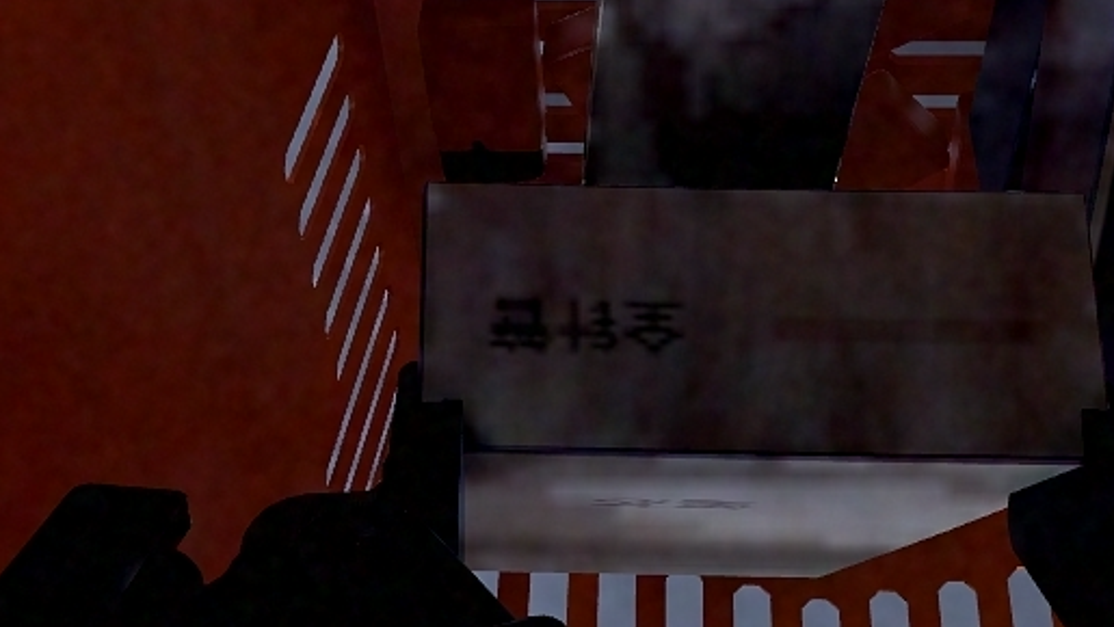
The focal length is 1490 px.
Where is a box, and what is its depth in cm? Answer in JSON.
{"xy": [792, 414], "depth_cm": 14.8}
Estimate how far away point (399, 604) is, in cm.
10.9
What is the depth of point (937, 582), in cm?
36.4
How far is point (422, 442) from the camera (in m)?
0.140
